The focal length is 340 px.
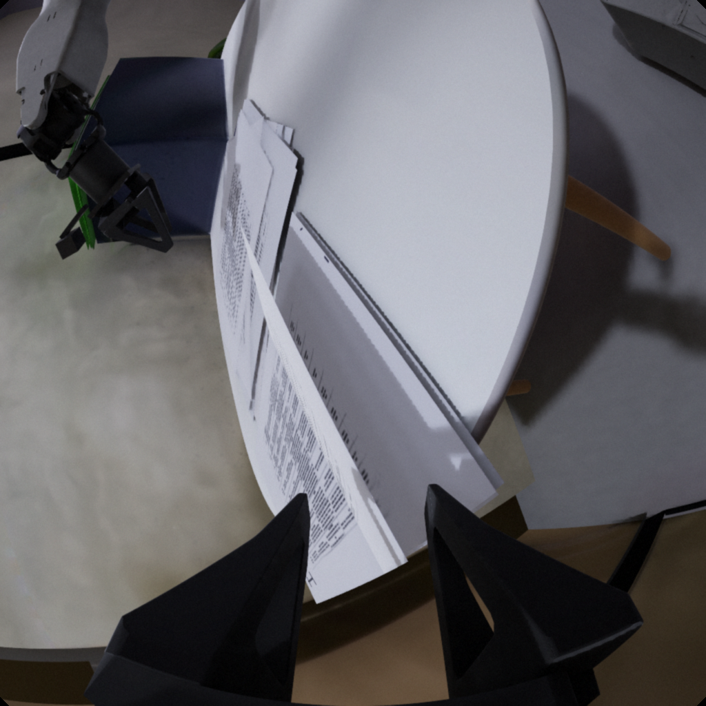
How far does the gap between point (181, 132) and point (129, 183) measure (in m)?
0.211

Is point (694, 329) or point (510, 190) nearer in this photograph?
point (510, 190)

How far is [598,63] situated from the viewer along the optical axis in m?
0.451

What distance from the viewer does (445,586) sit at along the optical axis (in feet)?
0.260

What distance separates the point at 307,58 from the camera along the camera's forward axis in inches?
7.67

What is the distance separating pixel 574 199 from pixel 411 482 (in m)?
0.348

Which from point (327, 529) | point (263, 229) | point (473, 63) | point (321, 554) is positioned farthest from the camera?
point (263, 229)

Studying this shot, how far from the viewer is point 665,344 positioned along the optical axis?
1.658 feet

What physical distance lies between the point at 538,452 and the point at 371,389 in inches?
34.52

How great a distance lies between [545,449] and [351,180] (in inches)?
35.67

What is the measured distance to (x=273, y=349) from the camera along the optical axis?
0.292m

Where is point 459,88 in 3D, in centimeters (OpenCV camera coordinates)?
(4.0, -9.9, 9.6)

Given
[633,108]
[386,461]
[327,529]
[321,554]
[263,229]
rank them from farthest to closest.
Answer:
[633,108] → [263,229] → [321,554] → [327,529] → [386,461]

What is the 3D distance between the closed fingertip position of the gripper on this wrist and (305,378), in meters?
0.063

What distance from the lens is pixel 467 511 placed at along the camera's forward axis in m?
0.078

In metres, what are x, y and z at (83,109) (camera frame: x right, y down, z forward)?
(-0.291, -0.263, 0.216)

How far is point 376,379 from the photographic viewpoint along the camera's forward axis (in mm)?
160

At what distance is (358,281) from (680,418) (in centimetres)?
78.2

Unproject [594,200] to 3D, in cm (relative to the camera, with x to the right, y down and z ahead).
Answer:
(28.6, -18.0, 30.3)

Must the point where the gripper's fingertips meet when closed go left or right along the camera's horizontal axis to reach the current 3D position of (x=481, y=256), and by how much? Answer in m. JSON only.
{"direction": "right", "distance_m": 0.039}

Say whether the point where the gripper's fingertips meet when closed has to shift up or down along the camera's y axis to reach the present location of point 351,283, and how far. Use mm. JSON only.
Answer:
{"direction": "up", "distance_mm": 87}

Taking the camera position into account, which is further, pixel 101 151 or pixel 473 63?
pixel 101 151

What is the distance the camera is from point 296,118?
0.223m

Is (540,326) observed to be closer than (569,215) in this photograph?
No

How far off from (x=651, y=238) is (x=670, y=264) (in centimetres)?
16.4

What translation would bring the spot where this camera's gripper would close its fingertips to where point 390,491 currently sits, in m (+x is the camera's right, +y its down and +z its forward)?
(0.014, 0.019, 0.053)

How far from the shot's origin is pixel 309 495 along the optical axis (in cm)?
26.1
